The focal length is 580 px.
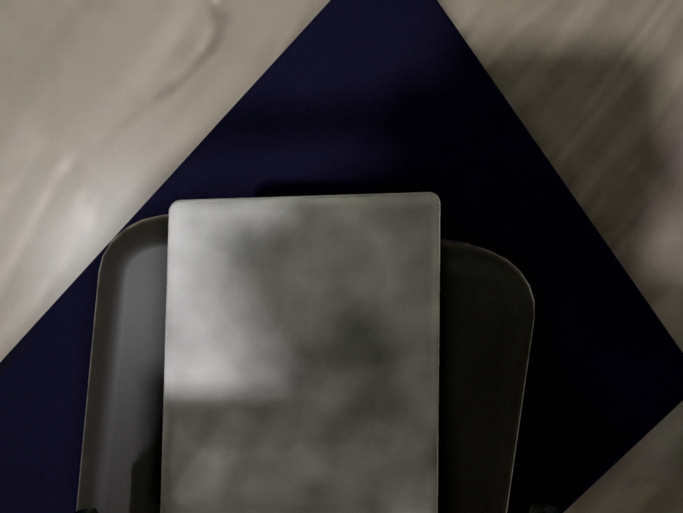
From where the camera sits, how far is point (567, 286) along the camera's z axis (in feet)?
0.449

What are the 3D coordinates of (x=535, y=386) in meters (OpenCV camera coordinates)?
(0.047, 0.031, 0.139)

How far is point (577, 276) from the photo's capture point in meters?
0.137

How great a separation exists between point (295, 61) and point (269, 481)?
0.283 feet

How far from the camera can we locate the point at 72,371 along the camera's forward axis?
0.133m

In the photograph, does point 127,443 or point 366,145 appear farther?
point 366,145

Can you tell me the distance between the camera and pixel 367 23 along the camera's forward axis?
12.8cm

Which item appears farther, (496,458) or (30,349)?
(30,349)

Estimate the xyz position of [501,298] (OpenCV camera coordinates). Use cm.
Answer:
(2.9, 0.8, 10.7)

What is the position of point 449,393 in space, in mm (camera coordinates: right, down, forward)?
(20, 25, 108)

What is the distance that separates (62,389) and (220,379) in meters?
0.058

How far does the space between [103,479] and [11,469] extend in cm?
4.4

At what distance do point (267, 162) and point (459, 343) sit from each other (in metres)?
0.058

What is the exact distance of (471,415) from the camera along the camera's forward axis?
0.109 meters

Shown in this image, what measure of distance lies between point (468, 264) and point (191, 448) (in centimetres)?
5.8

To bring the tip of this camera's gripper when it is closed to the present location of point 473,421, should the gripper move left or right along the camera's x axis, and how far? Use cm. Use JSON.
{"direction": "right", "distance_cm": 3.0}

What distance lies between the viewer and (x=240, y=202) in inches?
3.70

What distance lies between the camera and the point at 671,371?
140mm

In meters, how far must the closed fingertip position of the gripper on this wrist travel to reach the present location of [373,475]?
0.015

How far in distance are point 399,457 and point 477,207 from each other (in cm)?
6.1

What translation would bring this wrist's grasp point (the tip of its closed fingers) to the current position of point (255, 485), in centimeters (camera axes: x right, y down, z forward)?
(-1.0, -0.7, 0.5)

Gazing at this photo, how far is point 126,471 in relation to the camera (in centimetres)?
10.6

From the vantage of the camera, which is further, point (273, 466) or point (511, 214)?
point (511, 214)

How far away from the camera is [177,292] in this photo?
0.095 metres
